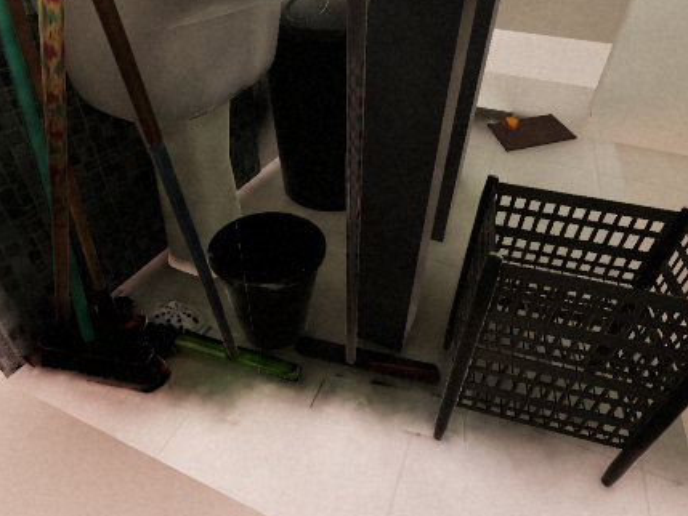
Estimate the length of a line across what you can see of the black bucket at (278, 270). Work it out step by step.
Physical size ≈ 32.1 cm
Edges: (249, 214), (306, 330)
Size in the image = √((306 - 249)² + (330 - 214)²) = 129 px
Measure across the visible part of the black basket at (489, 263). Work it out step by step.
Physical size ≈ 42.9 cm
Edges: (577, 437), (638, 205)
Size in the image = √((638 - 577)² + (437 - 205)²) = 240 px
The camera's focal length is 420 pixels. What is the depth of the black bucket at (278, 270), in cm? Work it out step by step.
Depth = focal length · physical size / size in the image = 420 · 32.1 / 129 = 104.5 cm
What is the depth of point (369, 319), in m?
1.024
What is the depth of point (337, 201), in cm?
149.9
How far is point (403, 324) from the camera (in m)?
0.988
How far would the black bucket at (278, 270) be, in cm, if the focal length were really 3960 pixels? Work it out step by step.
Depth = focal length · physical size / size in the image = 3960 · 32.1 / 129 = 985.4 cm
